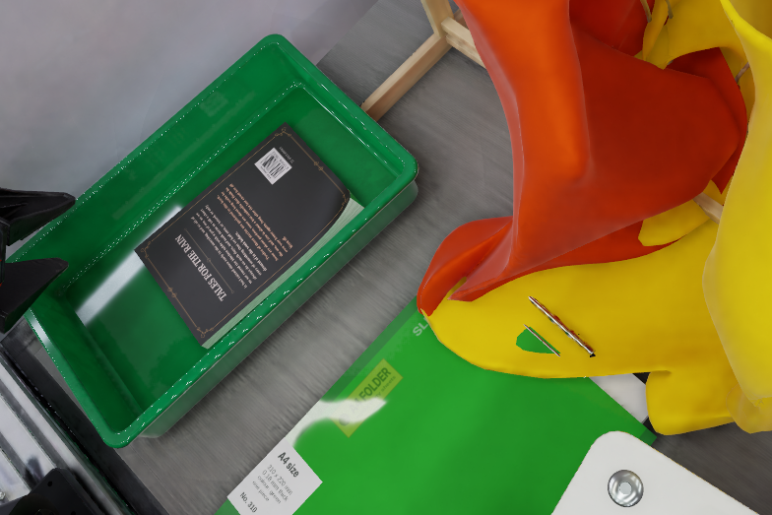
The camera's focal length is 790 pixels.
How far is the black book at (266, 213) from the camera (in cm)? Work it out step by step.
Real span ≈ 21.0 cm
Edges: (169, 300), (324, 163)
Span in pixels = √((324 - 169)² + (300 - 163)²) = 207 px
Distance from the camera = focal length × real span / span in pixels = 790 × 21.0 / 207 = 80.1 cm
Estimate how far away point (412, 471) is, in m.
0.684
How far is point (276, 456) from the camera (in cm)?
71.2
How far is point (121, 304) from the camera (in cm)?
82.3
